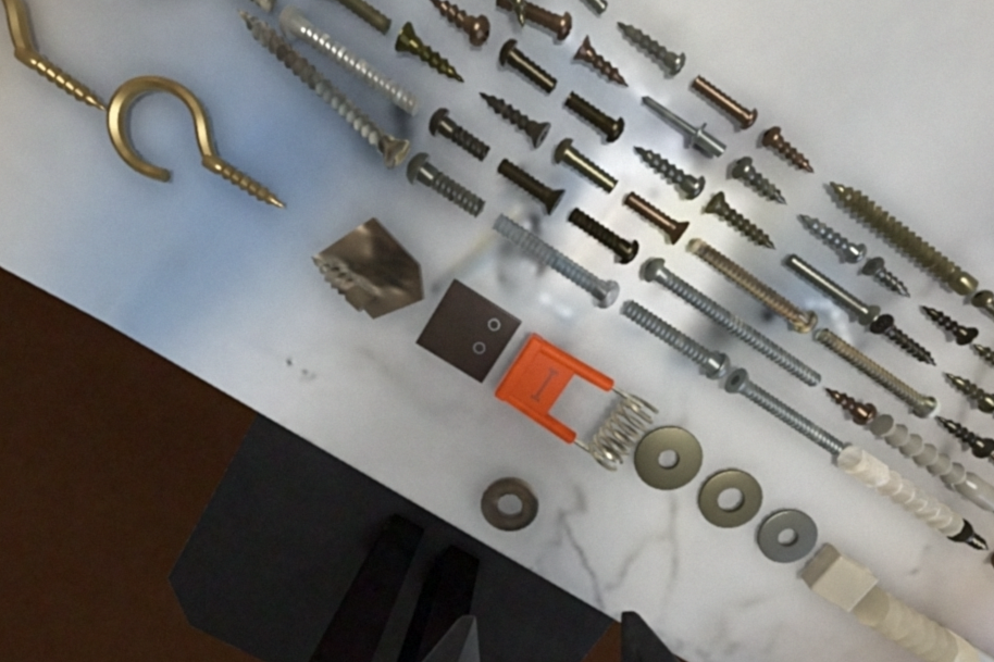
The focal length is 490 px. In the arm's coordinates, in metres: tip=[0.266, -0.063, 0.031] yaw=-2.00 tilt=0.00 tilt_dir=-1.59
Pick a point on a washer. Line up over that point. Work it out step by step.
Washer: pixel (516, 486)
Spot straight below the gripper: (546, 495)
Error right in the picture ≈ -0.010 m
Error up in the picture ≈ 0.004 m
Picture right, in the arm's axes = (cos(yaw), sin(yaw)) = (cos(-2.00), sin(-2.00)) = (-0.416, -0.909)
Picture up, in the arm's axes = (-sin(yaw), cos(yaw)) = (0.909, -0.416)
Move = error right · picture right + error up · picture up = -0.010 · (-0.416, -0.909) + 0.004 · (0.909, -0.416) = (0.008, 0.007) m
New position = tip + move = (0.266, -0.063) + (0.008, 0.007) = (0.274, -0.056) m
Distance to move = √(0.008² + 0.007²) = 0.011 m
Lined up before moving (within 0.02 m)? 0.011 < 0.02, so yes
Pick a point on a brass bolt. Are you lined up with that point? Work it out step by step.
Brass bolt: pixel (802, 319)
Spot straight below the gripper: (546, 495)
Error right in the picture ≈ 0.072 m
Error up in the picture ≈ 0.055 m
Picture right, in the arm's axes = (cos(yaw), sin(yaw)) = (cos(-2.00), sin(-2.00)) = (-0.416, -0.909)
Picture up, in the arm's axes = (-sin(yaw), cos(yaw)) = (0.909, -0.416)
Move = error right · picture right + error up · picture up = 0.072 · (-0.416, -0.909) + 0.055 · (0.909, -0.416) = (0.020, -0.088) m
New position = tip + move = (0.266, -0.063) + (0.020, -0.088) = (0.286, -0.151) m
Distance to move = √(0.020² + (-0.088)²) = 0.090 m
Lined up (within 0.02 m)? 0.090 ≥ 0.02, so no
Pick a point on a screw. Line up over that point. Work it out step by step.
Screw: pixel (307, 32)
Spot straight below the gripper: (546, 495)
Error right in the picture ≈ -0.053 m
Error up in the picture ≈ 0.128 m
Picture right, in the arm's axes = (cos(yaw), sin(yaw)) = (cos(-2.00), sin(-2.00)) = (-0.416, -0.909)
Picture up, in the arm's axes = (-sin(yaw), cos(yaw)) = (0.909, -0.416)
Move = error right · picture right + error up · picture up = -0.053 · (-0.416, -0.909) + 0.128 · (0.909, -0.416) = (0.138, -0.005) m
New position = tip + move = (0.266, -0.063) + (0.138, -0.005) = (0.404, -0.068) m
Distance to move = √(0.138² + (-0.005)²) = 0.138 m
Lined up before moving (within 0.02 m)? 0.138 ≥ 0.02, so no
